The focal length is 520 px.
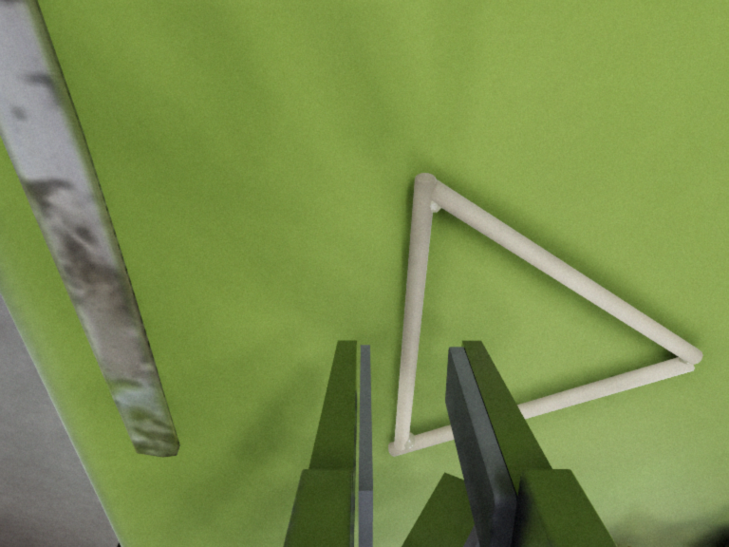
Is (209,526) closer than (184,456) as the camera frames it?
No

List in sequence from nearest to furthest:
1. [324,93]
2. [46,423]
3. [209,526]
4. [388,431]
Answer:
[324,93] < [388,431] < [209,526] < [46,423]

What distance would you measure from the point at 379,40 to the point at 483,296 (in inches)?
2.83

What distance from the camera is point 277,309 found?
0.469 feet

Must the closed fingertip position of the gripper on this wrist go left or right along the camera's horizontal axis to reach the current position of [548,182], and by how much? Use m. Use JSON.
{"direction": "right", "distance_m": 0.033}

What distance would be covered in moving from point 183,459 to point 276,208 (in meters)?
0.11

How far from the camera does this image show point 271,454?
7.33 inches

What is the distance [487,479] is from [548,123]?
0.07 metres

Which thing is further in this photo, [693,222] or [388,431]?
[388,431]

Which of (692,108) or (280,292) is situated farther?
(280,292)

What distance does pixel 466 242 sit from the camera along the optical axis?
0.13 metres

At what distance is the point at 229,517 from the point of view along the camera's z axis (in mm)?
214

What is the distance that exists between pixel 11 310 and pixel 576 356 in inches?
6.58

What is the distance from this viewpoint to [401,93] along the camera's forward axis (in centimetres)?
10.7

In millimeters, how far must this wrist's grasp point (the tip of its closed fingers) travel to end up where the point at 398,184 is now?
43

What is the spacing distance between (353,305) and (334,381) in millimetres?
48

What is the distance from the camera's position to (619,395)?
0.543ft

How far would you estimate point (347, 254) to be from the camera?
0.13 m

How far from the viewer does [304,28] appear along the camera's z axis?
0.325ft

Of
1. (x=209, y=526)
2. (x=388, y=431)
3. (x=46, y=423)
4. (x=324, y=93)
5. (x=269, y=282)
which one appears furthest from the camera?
(x=46, y=423)

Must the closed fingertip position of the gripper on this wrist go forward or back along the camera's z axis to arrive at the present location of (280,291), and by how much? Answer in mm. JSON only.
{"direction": "forward", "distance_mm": 26}

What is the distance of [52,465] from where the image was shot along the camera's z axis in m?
1.71

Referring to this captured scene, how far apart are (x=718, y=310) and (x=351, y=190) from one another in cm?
10.6

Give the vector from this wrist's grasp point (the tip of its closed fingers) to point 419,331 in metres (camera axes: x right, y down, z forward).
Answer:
(0.006, -0.005, 0.032)

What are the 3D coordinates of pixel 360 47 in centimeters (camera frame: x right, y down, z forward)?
(-0.1, -4.4, 10.1)

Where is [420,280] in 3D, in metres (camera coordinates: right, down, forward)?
(0.014, 0.002, 0.132)

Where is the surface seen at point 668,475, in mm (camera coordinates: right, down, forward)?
(111, 74, 191)
